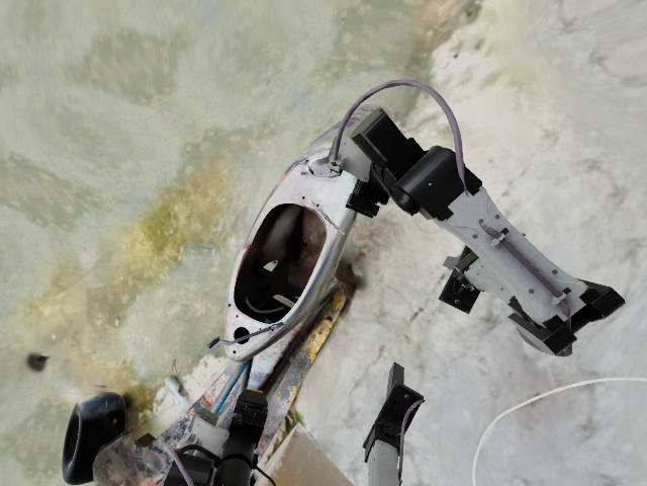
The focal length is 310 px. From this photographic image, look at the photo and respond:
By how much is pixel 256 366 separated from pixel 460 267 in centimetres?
101.5

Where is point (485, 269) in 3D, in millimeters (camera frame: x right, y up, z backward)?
(308, -51, -585)

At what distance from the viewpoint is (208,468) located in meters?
0.477

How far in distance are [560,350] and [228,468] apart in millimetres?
501

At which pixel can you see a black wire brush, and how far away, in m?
[215,342], 0.912 m

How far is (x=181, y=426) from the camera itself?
1.202 metres

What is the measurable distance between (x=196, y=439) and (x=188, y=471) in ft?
0.325

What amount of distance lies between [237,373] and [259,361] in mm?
331

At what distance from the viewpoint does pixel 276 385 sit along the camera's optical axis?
1.395 m

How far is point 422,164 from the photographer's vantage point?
1.219ft

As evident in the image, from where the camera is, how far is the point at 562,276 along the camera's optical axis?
34.1 cm

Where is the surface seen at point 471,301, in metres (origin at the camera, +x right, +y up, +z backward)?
(0.373, -0.146, -0.776)

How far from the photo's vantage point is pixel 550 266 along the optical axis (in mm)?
343

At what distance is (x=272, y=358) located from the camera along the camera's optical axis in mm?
1312

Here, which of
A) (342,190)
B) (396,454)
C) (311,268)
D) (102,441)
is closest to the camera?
(396,454)

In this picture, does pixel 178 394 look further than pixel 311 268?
Yes

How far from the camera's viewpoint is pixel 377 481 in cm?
58.3

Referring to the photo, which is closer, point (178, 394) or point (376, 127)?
point (376, 127)
